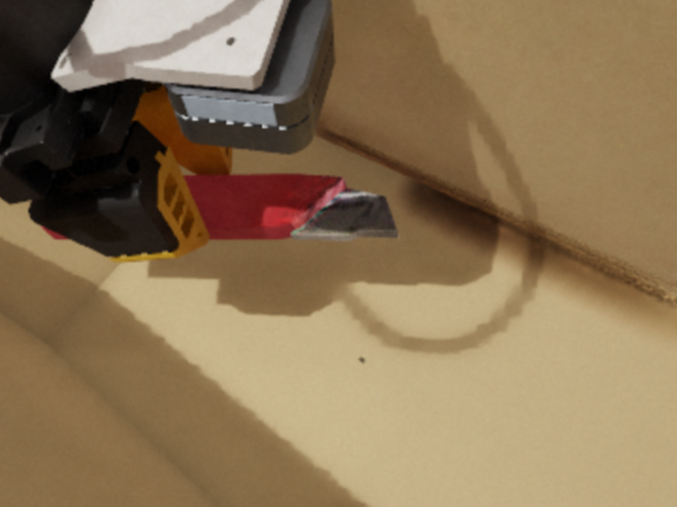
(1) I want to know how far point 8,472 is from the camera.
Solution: ~15.1 centimeters
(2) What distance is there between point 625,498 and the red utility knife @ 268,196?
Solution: ~18.3 centimeters
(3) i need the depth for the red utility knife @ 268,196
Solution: ~27.8 centimeters
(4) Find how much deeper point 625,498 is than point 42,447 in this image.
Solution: ~7.5 centimeters
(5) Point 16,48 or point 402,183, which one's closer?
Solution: point 16,48
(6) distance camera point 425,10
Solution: ~24.7 centimeters
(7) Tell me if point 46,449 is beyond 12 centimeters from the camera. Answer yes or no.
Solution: yes
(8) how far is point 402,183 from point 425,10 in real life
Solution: ~12.6 centimeters
